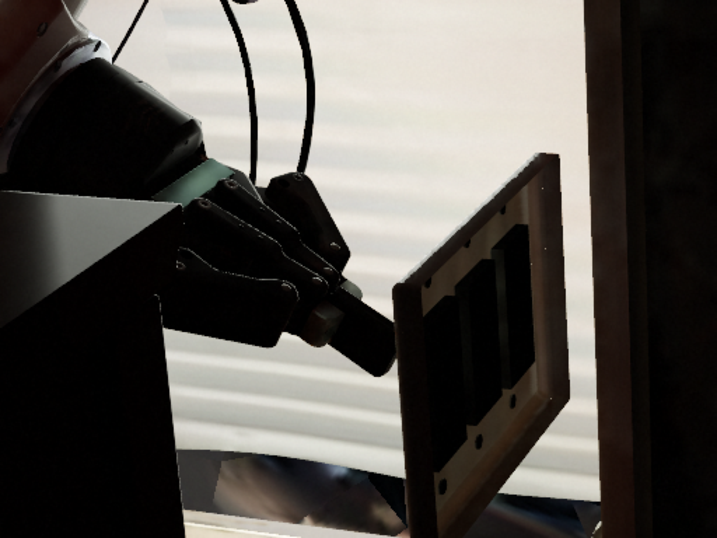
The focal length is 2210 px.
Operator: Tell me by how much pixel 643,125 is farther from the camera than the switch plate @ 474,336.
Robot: Close to 20.0 cm.
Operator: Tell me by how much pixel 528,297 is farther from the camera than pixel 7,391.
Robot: Close to 33.9 cm.
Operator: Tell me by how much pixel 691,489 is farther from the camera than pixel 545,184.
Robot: Close to 19.3 cm.
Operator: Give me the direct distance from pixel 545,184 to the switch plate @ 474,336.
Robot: I'd say 10.6 cm.
